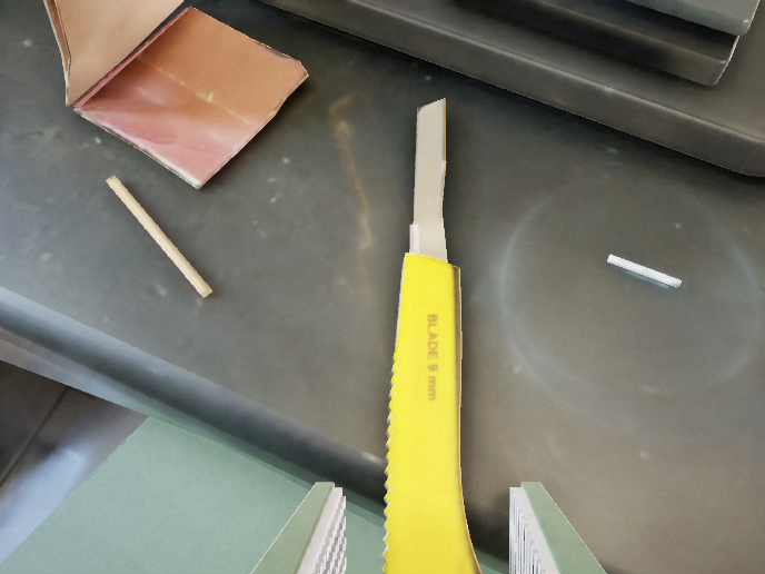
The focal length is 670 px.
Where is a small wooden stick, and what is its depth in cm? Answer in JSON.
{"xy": [186, 267], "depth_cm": 21.7}
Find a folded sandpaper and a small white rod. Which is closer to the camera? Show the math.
Folded sandpaper: at (214, 73), depth ≈ 24.9 cm
Small white rod: at (628, 265), depth ≈ 21.8 cm
Compare the depths: 21.8 < 24.9
Closer to the camera: small white rod
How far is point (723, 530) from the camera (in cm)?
18.7
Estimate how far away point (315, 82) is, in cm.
25.2
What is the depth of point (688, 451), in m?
0.196
